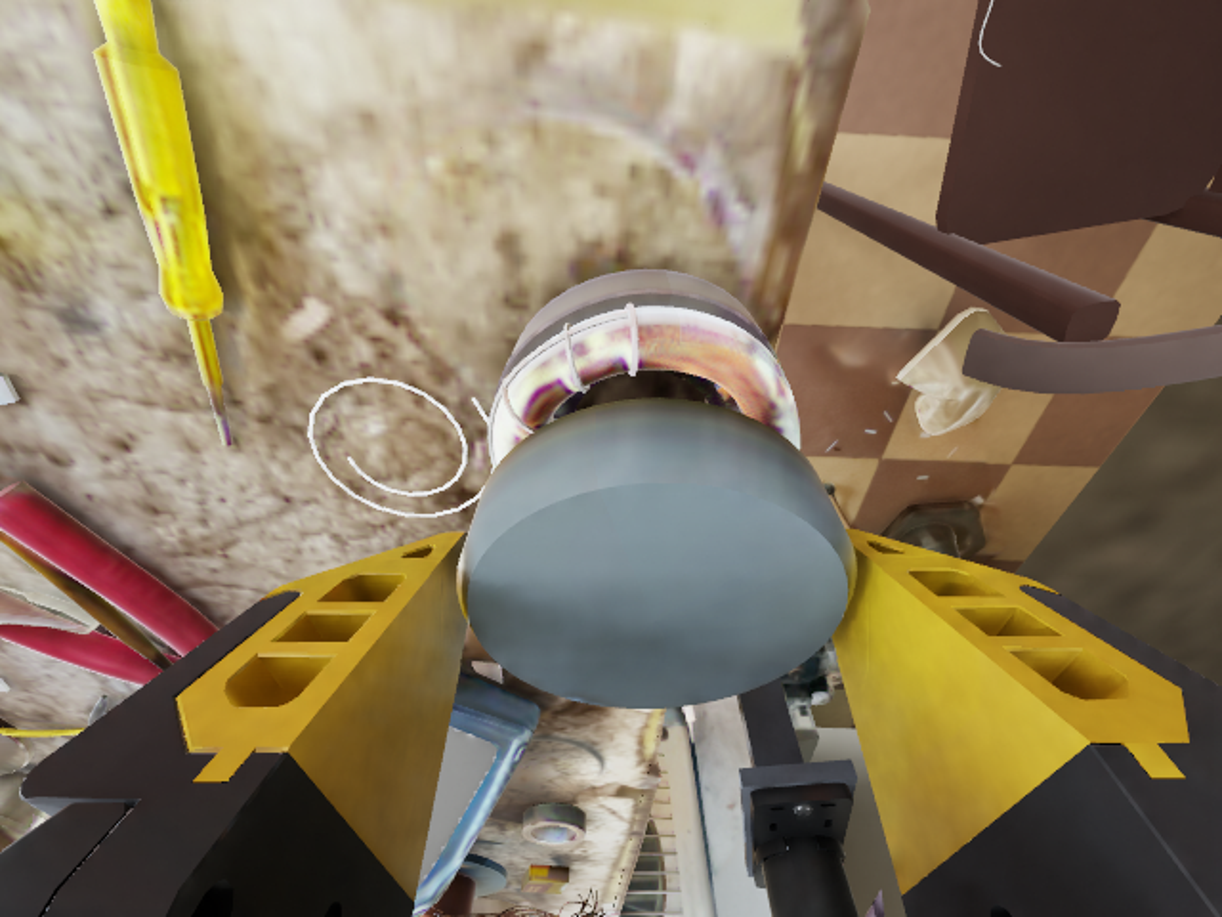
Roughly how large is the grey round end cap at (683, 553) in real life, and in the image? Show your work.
Physical size ≈ 7.1 cm
Edge pixels: (462, 553), (854, 553)
Size in pixels = 854 − 462 = 392 px
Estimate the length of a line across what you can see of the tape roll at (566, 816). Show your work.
Physical size ≈ 4.7 cm
Edge pixels: (523, 824), (586, 824)
Size in pixels = 586 − 523 = 63 px
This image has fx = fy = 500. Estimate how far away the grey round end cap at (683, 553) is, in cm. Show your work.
Depth = focal length × physical size ÷ size in pixels = 500 × 7.1 ÷ 392 = 9.1 cm
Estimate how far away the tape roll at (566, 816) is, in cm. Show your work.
Depth = focal length × physical size ÷ size in pixels = 500 × 4.7 ÷ 63 = 37.3 cm
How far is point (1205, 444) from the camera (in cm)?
114.2
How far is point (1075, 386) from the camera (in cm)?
35.9
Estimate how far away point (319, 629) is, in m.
0.082
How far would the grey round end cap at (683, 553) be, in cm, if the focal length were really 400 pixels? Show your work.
Depth = focal length × physical size ÷ size in pixels = 400 × 7.1 ÷ 392 = 7.2 cm
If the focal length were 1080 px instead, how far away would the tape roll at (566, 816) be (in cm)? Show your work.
Depth = focal length × physical size ÷ size in pixels = 1080 × 4.7 ÷ 63 = 80.6 cm
